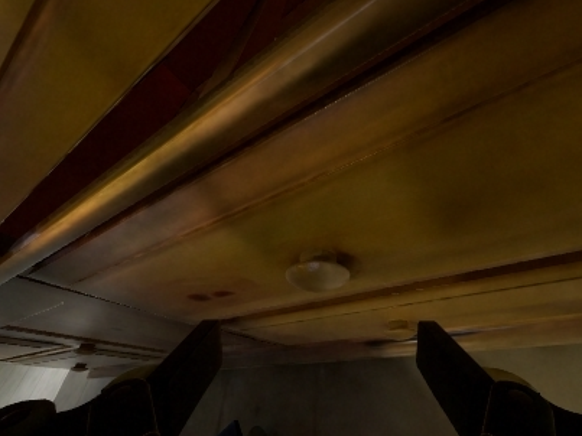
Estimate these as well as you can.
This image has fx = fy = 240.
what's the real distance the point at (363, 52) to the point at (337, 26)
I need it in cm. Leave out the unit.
1.1
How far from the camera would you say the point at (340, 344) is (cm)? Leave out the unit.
50.7
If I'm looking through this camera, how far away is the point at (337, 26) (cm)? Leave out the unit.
7.0
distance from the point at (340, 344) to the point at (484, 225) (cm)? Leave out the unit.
47.0
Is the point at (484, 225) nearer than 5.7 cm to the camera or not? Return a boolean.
false
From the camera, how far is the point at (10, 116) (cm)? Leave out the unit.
11.2
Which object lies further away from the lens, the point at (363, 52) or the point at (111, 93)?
point at (111, 93)
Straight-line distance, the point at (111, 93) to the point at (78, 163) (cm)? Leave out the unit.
30.0
